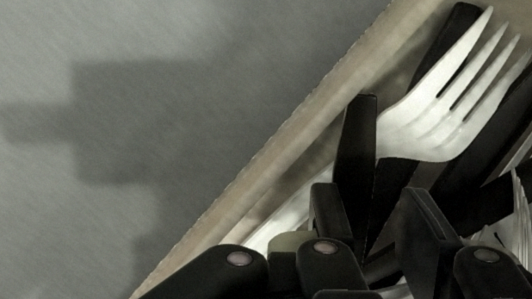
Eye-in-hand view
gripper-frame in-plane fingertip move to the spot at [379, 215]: 10 millimeters to the right and 13 millimeters down.
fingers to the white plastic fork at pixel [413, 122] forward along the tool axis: 5 millimeters.
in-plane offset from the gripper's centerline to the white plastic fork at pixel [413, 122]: 13 millimeters to the right and 27 millimeters up.
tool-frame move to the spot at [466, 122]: 28 millimeters to the right, 26 millimeters up and 7 millimeters forward.
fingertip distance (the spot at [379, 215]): 32 millimeters.
